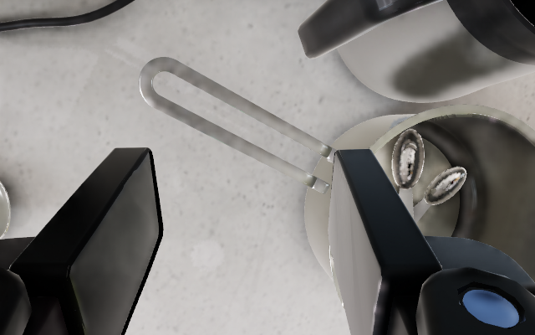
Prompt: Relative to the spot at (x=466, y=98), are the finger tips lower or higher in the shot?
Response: lower

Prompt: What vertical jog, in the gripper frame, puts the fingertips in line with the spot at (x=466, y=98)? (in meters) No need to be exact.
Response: down by 0.06

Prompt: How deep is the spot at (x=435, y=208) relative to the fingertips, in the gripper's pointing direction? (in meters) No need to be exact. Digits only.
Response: 0.23

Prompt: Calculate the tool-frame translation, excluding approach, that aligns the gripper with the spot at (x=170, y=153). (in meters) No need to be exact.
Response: left by 0.08 / down by 0.09

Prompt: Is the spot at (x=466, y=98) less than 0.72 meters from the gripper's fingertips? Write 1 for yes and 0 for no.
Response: 1

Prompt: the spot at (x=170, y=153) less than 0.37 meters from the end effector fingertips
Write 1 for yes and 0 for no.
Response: 1

